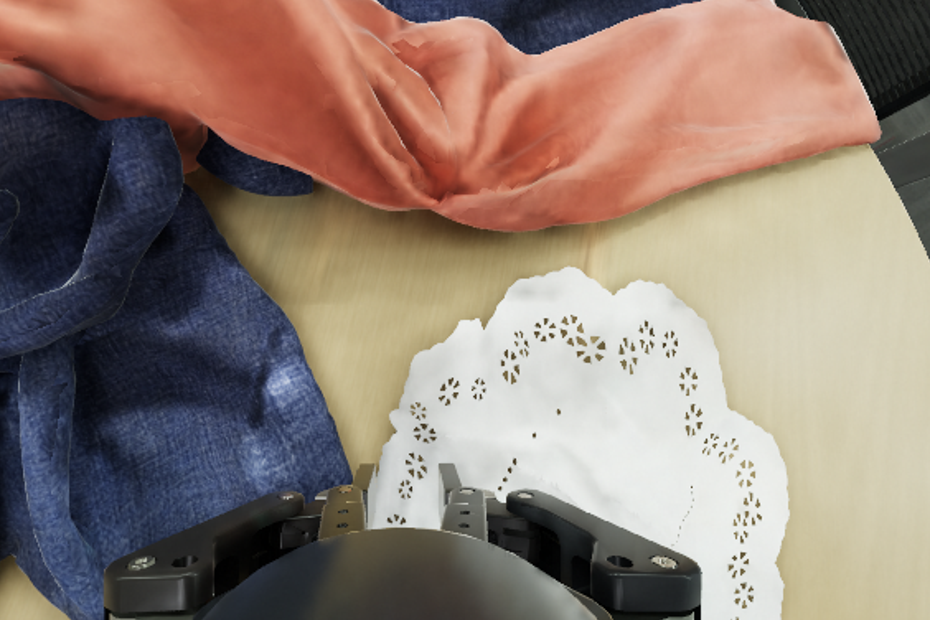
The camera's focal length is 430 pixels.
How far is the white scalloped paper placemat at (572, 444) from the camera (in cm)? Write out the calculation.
Real size ≈ 22.5 cm
Edge pixels: (434, 346), (783, 595)
Apparent size = sqrt((783 - 434)^2 + (595 - 346)^2) = 429 px
Depth = focal length * real size / apparent size = 430 * 22.5 / 429 = 22.6 cm
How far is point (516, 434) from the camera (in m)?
0.212
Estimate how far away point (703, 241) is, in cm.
26.5
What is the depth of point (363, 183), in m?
0.198
